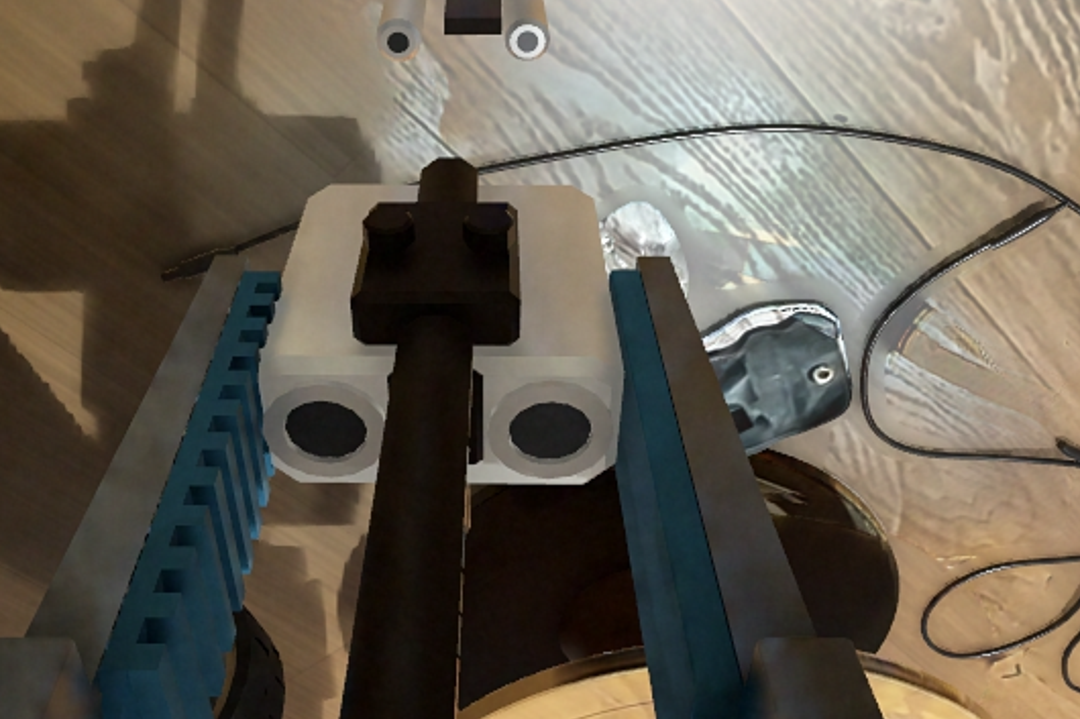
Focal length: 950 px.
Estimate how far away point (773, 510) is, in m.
0.592
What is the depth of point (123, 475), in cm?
7.6
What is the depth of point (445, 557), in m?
0.066
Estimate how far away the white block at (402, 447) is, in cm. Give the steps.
Actual size ≈ 3.5 cm
Opposite edges: (279, 469), (621, 409)
Size in pixels = √((621 - 279)² + (469 - 409)²) = 347 px
Depth = focal length × actual size / size in pixels = 950 × 3.5 / 347 = 9.6 cm
